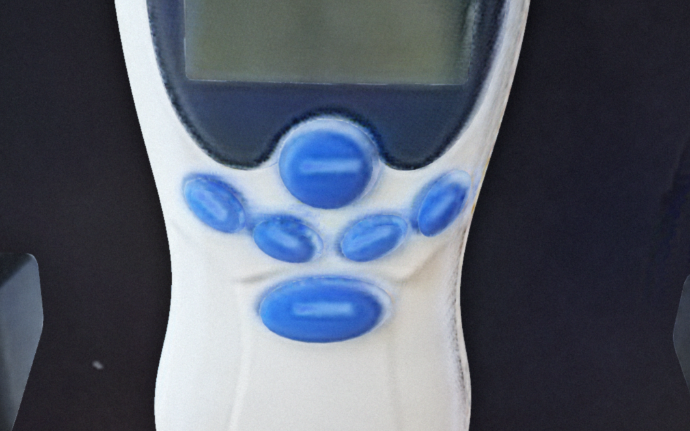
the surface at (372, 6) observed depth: 13.6 cm
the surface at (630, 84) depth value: 17.2 cm
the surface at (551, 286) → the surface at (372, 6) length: 8.4 cm
